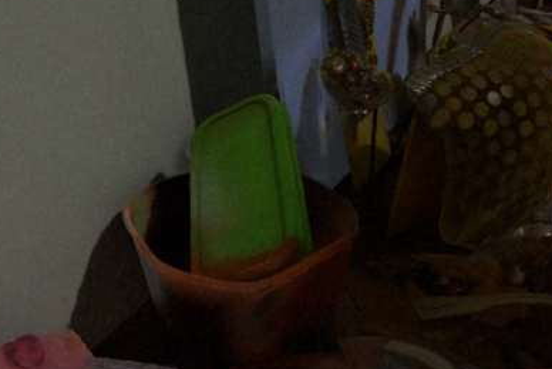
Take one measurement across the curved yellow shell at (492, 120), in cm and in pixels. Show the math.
Physical size: about 17.2 cm
Opposite edges: (476, 250), (506, 21)
Apparent size = sqrt((506 - 476)^2 + (250 - 21)^2) = 231 px
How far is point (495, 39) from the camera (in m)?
0.46
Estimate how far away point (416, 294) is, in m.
0.43
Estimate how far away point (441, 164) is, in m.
0.49
